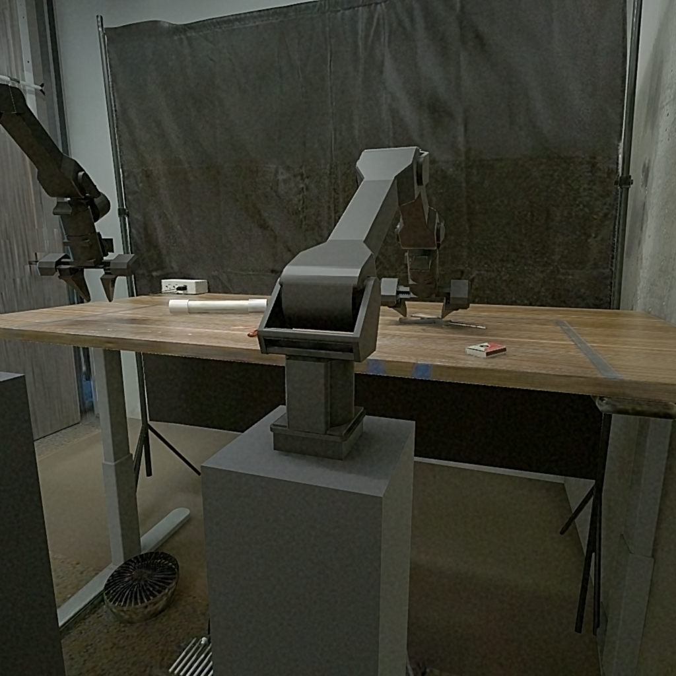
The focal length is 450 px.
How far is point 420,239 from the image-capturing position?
2.554 feet

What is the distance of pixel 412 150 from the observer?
53.6 cm

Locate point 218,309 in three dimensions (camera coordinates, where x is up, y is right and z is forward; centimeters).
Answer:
(6.8, -29.0, 110.6)

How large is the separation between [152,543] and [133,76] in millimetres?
1579

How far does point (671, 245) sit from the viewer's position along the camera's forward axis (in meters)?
1.03

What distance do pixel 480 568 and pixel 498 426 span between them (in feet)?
1.66

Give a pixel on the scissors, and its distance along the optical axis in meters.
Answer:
(412, 320), 0.952 meters

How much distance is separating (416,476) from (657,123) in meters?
1.57

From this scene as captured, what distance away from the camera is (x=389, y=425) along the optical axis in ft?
1.38

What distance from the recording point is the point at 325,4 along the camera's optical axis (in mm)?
1312

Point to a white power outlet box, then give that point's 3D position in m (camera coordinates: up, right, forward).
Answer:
(177, 286), at (0.177, -0.546, 1.549)

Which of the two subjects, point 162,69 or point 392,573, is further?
point 162,69

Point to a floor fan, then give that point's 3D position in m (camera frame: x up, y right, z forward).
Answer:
[133, 599], at (-0.724, -0.565, 1.256)

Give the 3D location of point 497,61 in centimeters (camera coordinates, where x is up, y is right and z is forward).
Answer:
(76.1, 43.8, 124.8)

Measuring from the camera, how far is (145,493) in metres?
1.94

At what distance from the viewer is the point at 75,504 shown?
1856 mm

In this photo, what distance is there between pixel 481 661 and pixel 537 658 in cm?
14.5

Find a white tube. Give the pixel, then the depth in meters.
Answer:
(234,307), 1.106 meters

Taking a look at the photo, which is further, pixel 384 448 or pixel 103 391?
pixel 103 391

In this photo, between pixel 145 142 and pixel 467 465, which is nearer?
pixel 145 142

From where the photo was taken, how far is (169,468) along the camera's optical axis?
2157 mm
